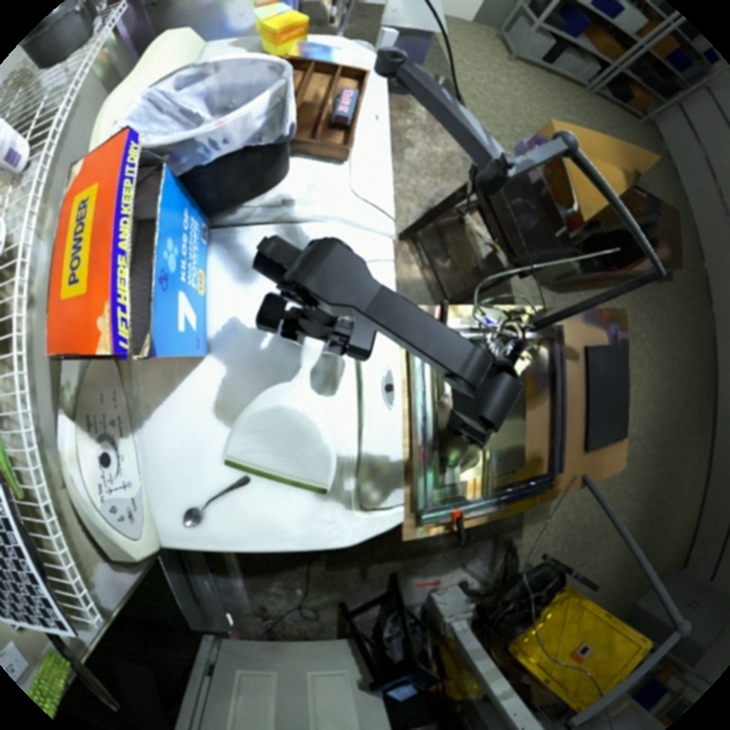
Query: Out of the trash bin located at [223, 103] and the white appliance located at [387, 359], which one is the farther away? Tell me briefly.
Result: Probably the white appliance.
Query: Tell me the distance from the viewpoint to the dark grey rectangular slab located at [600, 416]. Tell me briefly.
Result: Looks like 0.853 meters.
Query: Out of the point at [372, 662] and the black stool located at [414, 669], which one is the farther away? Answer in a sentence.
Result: It would be the point at [372, 662].
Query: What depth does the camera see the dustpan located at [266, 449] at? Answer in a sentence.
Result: The depth is 0.539 meters.
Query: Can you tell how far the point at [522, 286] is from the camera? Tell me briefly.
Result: About 1.730 meters from the camera.
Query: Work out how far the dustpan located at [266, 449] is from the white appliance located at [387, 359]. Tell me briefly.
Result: Close to 0.310 meters.
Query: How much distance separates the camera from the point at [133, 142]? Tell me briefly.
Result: 0.261 meters or so.
